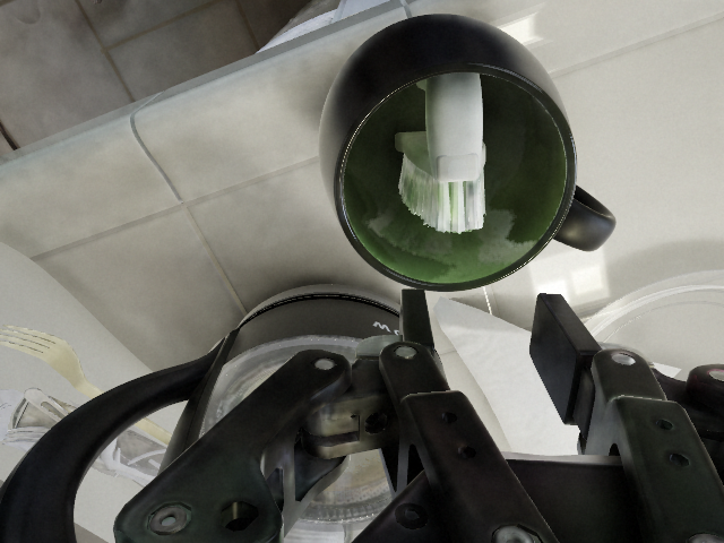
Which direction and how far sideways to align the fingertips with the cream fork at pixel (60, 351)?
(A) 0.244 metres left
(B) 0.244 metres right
A

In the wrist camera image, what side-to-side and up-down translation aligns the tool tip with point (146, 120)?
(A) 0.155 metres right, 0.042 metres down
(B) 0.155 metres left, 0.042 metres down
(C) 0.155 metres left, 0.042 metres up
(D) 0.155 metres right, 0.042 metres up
C

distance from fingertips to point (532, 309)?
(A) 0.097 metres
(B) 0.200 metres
B

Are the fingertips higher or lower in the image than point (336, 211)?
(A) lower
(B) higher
A

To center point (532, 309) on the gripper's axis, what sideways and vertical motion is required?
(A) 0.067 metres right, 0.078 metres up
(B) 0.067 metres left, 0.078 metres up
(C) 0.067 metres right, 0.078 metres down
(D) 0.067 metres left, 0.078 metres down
C

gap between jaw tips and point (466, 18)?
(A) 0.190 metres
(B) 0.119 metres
B

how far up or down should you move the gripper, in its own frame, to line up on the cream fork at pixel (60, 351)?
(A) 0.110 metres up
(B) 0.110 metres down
B

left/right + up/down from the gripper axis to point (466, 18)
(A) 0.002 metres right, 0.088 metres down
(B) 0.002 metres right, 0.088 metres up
B

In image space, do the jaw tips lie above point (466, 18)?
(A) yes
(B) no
B

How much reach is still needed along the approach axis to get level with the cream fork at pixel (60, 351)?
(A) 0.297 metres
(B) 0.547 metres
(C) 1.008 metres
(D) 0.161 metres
D

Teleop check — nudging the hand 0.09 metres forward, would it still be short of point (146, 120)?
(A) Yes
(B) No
A

